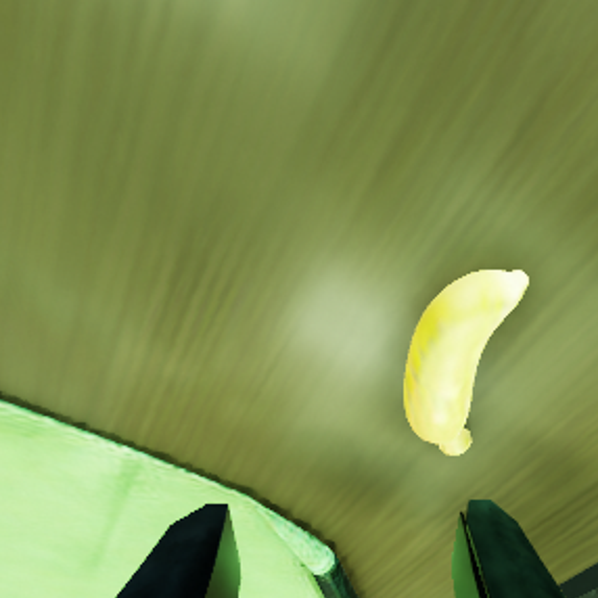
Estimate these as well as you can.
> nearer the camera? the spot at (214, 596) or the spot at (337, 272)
the spot at (214, 596)
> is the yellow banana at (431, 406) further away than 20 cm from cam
no
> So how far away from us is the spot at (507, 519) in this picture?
approx. 8.1 cm
